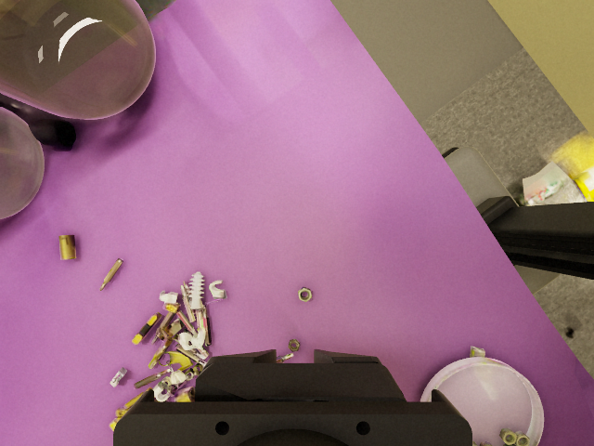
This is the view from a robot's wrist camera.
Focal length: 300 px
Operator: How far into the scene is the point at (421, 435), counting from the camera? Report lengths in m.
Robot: 0.085 m.
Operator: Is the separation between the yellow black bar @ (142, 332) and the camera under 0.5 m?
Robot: Yes.
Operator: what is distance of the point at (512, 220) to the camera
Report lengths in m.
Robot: 0.694 m.
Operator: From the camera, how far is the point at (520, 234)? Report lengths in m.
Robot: 0.636 m.
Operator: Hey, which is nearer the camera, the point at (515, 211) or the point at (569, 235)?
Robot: The point at (569, 235).
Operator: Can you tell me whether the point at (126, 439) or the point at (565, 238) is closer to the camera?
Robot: The point at (126, 439).
